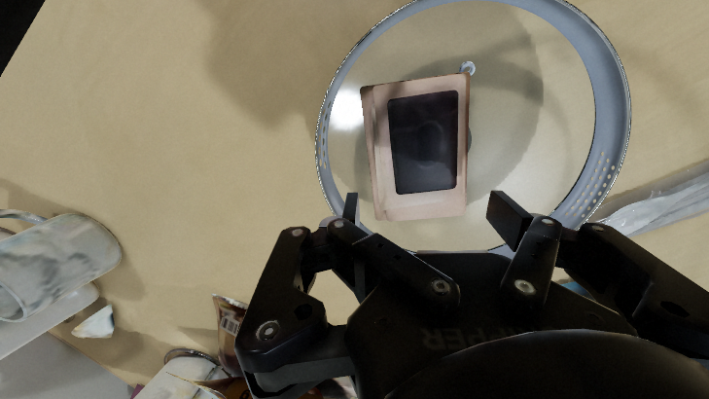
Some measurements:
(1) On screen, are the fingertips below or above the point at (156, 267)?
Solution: above
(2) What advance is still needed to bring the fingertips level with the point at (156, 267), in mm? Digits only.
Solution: 137
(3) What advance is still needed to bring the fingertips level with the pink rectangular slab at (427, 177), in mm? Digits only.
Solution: 22
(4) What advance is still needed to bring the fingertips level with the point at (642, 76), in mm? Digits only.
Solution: 59
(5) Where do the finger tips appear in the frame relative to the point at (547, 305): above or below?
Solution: above
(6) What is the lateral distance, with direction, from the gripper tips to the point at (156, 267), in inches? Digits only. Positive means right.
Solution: -14.6
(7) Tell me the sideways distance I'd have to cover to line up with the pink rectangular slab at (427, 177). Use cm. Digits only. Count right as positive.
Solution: +1.0
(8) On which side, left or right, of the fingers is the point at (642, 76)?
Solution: right
